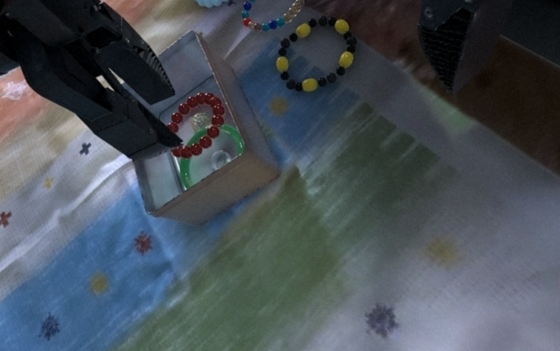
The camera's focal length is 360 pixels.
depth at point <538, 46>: 584 mm
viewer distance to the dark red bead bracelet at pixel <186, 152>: 360 mm
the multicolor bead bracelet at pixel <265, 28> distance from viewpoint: 381 mm
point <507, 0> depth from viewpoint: 143 mm
